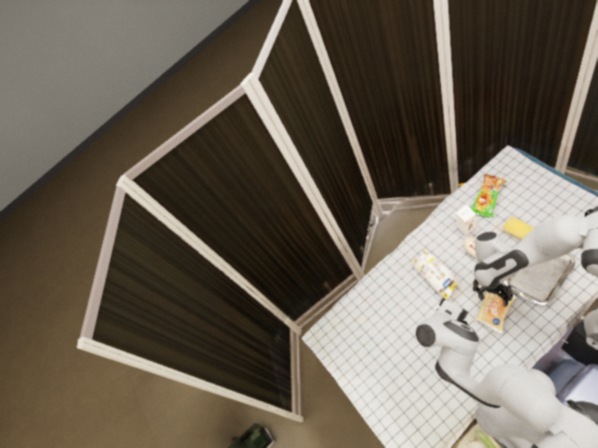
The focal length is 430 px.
### Give the depth of the white carton box located at column 466, row 222 relative to the camera.
1.88 metres

### Give the depth of the white plastic package located at column 447, row 282 relative to the camera.
1.86 metres

### Give the depth of the dark green box located at column 238, row 443 relative to the camera.
2.54 metres

### Give the depth of the point at column 83, row 333 relative to the camera.
1.13 metres

### Give the depth of the point at column 384, row 340 relative to the camera.
1.87 metres

### Give the depth of the point at column 354, row 105 relative to the camera.
2.15 metres

### Please report the distance between the lens and the point at column 215, row 375.
1.71 metres

### Could you check if the point at column 561, row 107 is closer to the camera than 1 metre?
no

